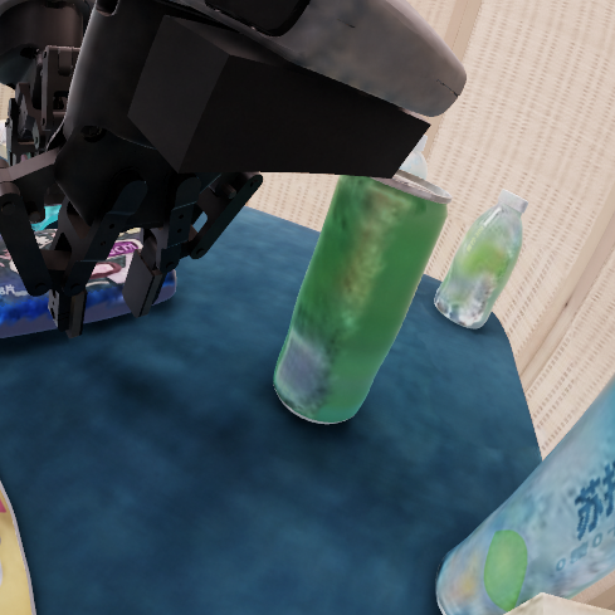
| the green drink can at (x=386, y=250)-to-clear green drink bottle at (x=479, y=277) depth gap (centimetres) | 20.9 |
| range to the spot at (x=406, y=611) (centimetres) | 14.4 |
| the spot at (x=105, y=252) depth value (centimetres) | 15.8 |
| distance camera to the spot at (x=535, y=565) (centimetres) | 11.1 |
